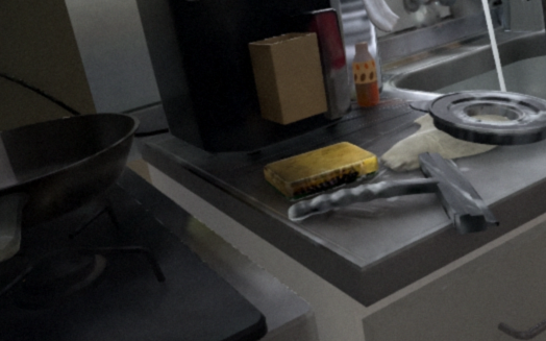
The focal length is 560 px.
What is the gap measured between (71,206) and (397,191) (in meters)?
0.305

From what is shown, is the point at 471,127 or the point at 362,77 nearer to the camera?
the point at 471,127

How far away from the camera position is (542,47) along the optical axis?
108.2cm

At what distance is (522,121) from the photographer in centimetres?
58.2

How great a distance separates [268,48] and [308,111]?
84 millimetres

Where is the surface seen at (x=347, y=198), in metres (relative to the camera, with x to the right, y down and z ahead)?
(0.064, 0.024, 0.484)

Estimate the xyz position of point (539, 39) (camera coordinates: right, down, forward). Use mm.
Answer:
(509, -251, 1079)

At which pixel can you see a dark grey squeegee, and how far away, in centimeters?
(447, 172), 50.2 centimeters

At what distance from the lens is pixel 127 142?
57.6 centimetres

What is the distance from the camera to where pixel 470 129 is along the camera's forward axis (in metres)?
0.561

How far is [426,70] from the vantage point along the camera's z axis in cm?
97.8

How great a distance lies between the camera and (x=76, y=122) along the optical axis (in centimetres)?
71.8

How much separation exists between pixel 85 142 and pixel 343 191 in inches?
14.72

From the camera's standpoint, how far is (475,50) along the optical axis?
1.035 m

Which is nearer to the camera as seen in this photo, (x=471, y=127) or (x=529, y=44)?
(x=471, y=127)

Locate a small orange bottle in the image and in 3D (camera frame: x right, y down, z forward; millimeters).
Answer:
[367, 67], at (132, -145, 787)

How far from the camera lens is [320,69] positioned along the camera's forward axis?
24.06 inches

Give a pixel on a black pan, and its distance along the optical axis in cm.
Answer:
(30, 162), 71.3 cm

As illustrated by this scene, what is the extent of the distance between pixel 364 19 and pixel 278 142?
9.93 inches

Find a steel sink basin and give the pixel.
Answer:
[480, 57]
